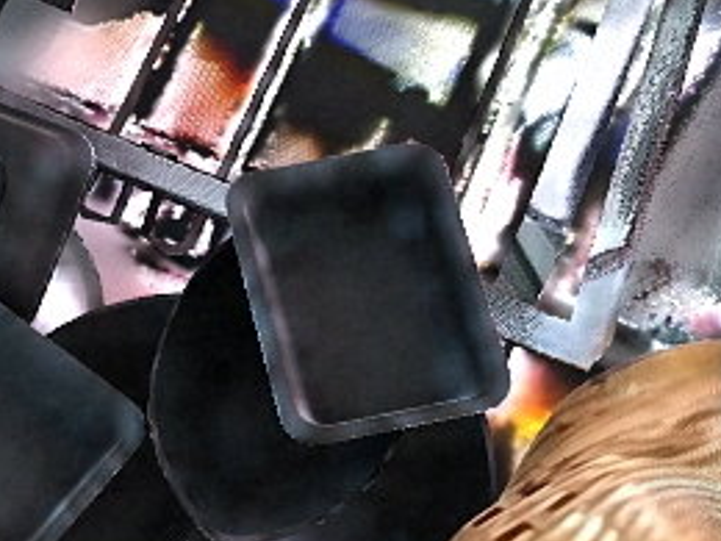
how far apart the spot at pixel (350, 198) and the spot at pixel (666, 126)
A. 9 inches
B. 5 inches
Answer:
B
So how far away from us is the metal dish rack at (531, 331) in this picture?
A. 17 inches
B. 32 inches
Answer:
B
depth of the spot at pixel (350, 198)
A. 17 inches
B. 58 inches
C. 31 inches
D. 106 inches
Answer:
C
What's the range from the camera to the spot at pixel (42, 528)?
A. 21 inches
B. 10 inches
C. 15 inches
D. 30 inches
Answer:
D
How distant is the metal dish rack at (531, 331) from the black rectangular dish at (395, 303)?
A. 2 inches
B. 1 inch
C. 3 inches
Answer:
A
